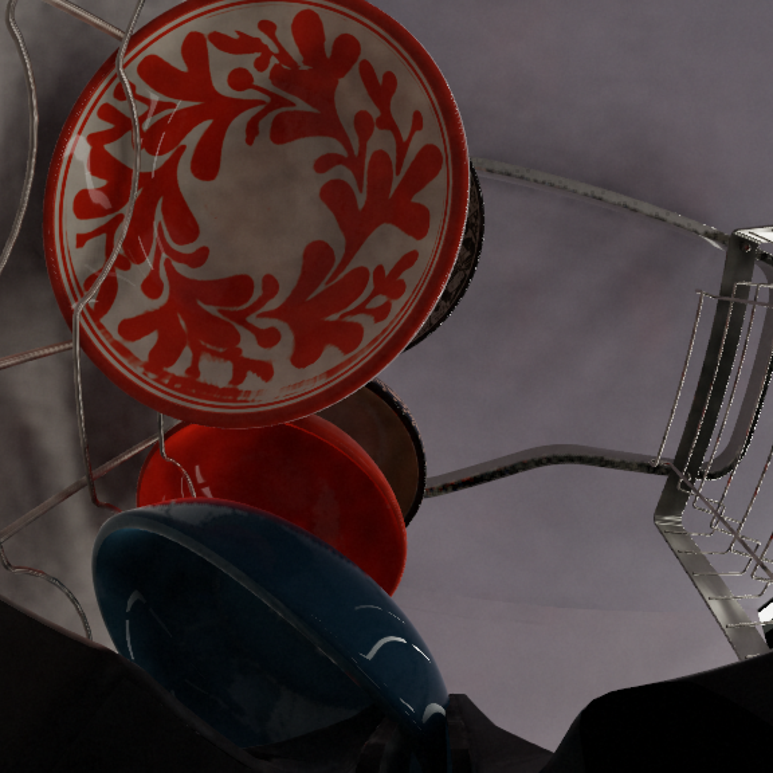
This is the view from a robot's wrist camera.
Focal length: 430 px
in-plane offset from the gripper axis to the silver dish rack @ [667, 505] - Right by 19.7 cm, then down by 7.2 cm
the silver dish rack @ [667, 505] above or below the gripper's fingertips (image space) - Above
